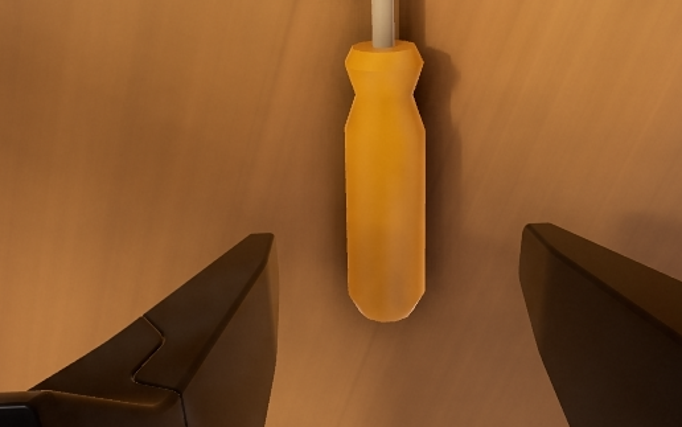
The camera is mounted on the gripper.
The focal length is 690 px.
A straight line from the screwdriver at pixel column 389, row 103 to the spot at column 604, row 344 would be sixty-one millimetres long.
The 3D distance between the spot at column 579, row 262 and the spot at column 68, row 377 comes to sixty-four millimetres.
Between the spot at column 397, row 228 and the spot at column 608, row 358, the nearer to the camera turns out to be the spot at column 608, row 358.
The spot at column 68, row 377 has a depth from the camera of sixty-five millimetres.
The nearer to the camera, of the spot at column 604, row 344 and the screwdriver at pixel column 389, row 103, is the spot at column 604, row 344.
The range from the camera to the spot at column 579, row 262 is ninety-two millimetres.
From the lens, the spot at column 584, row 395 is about ninety-one millimetres away.
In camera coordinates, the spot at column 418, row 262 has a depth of one hundred forty-one millimetres.
